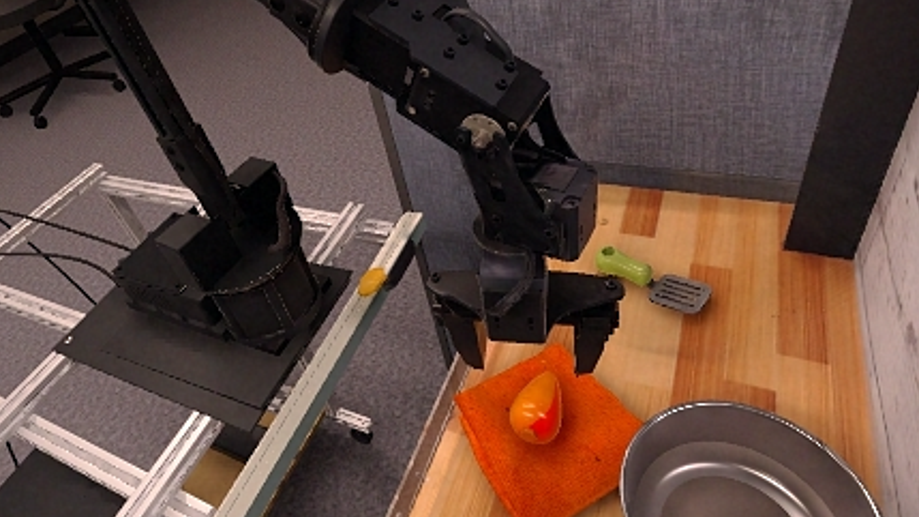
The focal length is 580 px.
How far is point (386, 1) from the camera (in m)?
0.239
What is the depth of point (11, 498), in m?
0.739
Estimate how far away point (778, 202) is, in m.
0.508
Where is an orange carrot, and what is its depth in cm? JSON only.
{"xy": [534, 408], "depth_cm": 36.9}
